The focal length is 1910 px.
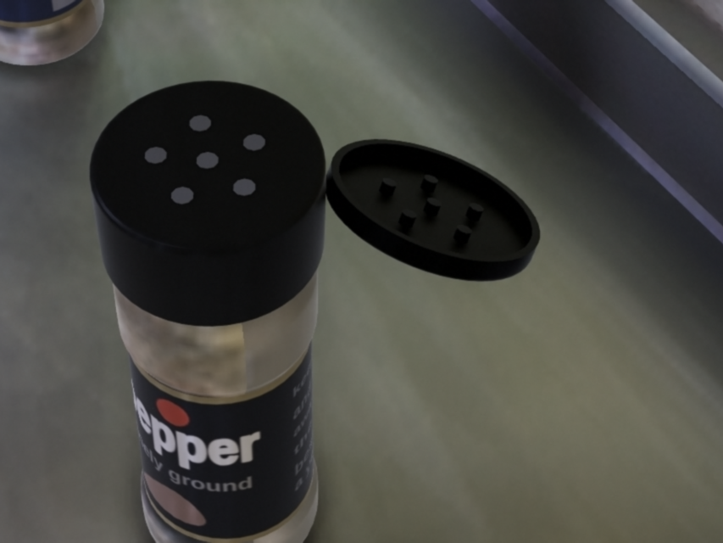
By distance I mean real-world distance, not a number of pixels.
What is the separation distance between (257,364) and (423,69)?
17.6 centimetres

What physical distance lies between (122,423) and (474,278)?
13.1 centimetres

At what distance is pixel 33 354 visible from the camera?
443 mm

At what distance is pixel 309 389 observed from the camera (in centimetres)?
37.6

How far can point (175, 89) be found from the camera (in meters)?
0.342

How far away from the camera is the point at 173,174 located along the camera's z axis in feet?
1.080

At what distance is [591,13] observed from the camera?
1.577ft

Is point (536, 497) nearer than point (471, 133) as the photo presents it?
Yes

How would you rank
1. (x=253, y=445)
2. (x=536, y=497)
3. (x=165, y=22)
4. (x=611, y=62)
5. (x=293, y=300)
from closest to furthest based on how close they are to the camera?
(x=293, y=300), (x=253, y=445), (x=536, y=497), (x=611, y=62), (x=165, y=22)

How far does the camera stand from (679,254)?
465mm

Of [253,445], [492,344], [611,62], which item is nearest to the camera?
[253,445]

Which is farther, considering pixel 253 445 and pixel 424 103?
pixel 424 103

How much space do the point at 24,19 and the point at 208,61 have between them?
5.0 cm

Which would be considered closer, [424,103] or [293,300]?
[293,300]

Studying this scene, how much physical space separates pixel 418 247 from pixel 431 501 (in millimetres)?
110

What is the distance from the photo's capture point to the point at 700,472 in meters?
0.425

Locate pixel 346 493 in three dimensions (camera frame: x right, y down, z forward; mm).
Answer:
(-3, 49, 420)

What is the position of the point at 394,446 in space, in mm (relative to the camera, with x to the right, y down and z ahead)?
(7, 39, 428)

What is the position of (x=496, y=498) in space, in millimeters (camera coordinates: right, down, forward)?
(30, 50, 419)

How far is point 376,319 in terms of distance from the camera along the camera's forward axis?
45.1cm

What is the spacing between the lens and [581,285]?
45.9 cm

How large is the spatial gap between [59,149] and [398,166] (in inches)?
6.11

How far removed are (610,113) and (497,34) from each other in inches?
1.68
